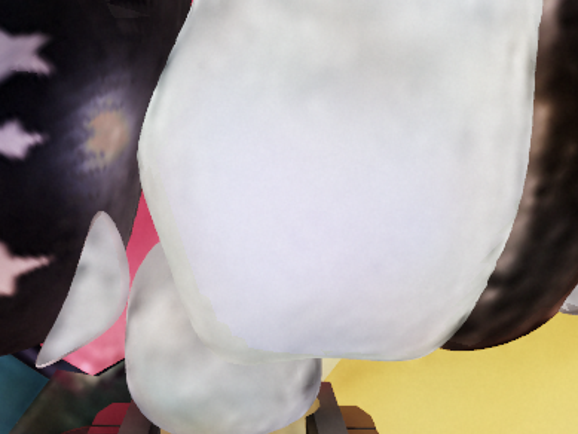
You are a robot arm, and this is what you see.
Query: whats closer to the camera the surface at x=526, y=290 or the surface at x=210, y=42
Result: The surface at x=210, y=42.
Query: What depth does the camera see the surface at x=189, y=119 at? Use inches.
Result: 3.8 inches.
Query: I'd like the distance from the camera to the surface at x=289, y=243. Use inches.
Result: 3.8 inches.
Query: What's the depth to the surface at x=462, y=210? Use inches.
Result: 4.1 inches.
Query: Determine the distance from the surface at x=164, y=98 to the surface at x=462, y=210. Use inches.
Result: 1.7 inches.
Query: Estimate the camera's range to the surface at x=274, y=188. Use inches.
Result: 3.7 inches.
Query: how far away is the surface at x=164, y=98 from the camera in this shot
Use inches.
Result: 4.0 inches.
